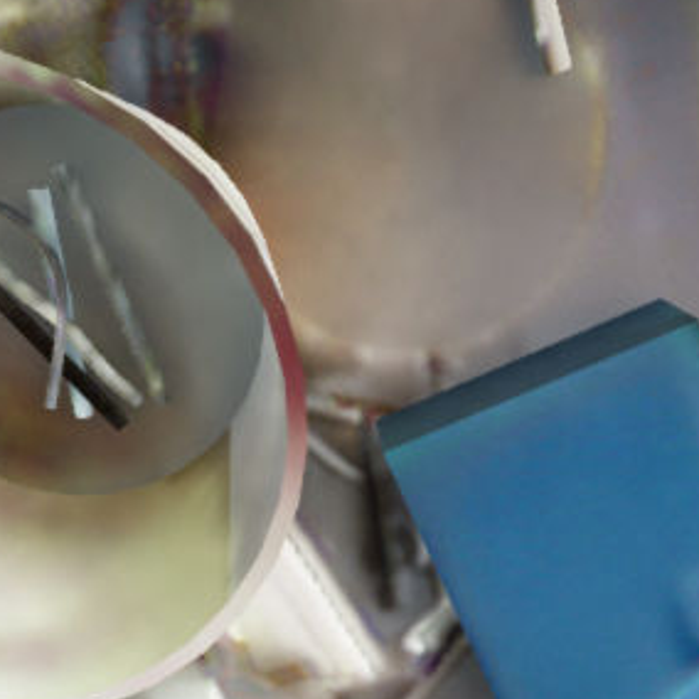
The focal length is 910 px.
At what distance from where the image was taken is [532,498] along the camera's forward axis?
0.676 feet

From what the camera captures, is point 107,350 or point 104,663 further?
point 107,350

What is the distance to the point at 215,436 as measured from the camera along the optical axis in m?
0.218

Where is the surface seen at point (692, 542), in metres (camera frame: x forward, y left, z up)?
(0.211, -0.079, -0.045)

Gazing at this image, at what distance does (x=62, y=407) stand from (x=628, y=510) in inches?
5.28

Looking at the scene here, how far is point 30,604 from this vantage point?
6.96 inches

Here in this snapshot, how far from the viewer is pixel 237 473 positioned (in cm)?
18.5

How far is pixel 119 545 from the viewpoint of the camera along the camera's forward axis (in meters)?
0.195

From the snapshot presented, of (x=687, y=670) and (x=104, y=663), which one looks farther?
(x=687, y=670)

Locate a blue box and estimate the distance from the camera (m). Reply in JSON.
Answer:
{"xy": [601, 537], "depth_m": 0.210}

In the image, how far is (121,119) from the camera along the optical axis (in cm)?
12.5

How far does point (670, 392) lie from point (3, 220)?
151 millimetres

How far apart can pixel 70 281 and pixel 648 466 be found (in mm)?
136

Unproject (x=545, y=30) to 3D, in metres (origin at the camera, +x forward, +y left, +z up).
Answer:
(0.198, -0.040, 0.065)

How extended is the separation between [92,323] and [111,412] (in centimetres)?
2.1

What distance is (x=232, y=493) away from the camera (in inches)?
7.10

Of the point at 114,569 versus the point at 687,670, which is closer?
the point at 114,569

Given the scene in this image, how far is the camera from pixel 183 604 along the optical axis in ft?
0.522
